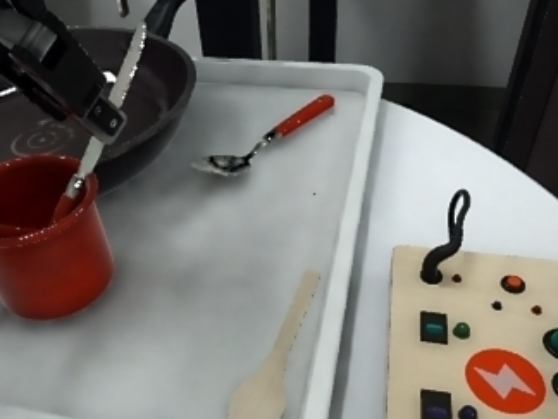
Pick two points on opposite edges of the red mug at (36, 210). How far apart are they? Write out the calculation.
Real size ≈ 10.8 cm
Opposite edges: (10, 310), (51, 155)
Size in pixels = √((51 - 10)² + (310 - 155)²) = 160 px
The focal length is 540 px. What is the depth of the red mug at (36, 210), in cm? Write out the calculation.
Distance = focal length · real size / size in pixels = 540 · 10.8 / 160 = 36.5 cm
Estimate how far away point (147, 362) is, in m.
0.335
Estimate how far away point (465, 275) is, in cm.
34.2
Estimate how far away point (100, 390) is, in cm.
32.2
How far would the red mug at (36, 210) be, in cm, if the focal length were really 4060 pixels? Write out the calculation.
Distance = focal length · real size / size in pixels = 4060 · 10.8 / 160 = 274.1 cm
